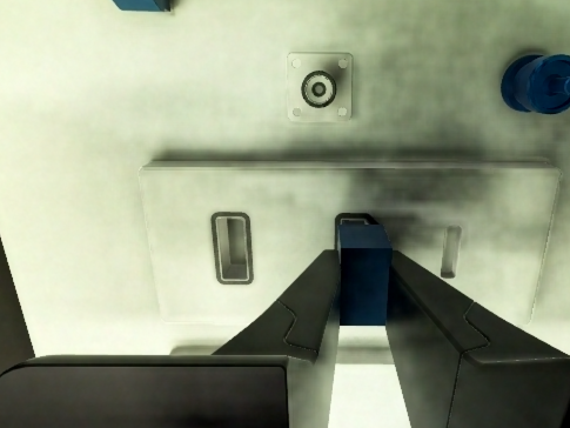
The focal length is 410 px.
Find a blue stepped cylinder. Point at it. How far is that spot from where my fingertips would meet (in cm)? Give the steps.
Where the fingertips would meet: at (355, 268), depth ≈ 11.2 cm
Blue stepped cylinder: at (544, 77), depth ≈ 9.9 cm
Ahead = object depth - fingertip depth = 9.9 - 11.2 = -1.3 cm
Right of the fingertips ≈ 4.5 cm
Down from the fingertips ≈ -4.7 cm
Straight-line distance = sqrt(ahead^2 + right^2 + down^2) = sqrt((-1.3)^2 + 4.5^2 + (-4.7)^2) = 6.6 cm
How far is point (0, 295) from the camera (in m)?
0.144
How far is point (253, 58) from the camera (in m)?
0.111
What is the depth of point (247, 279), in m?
0.124
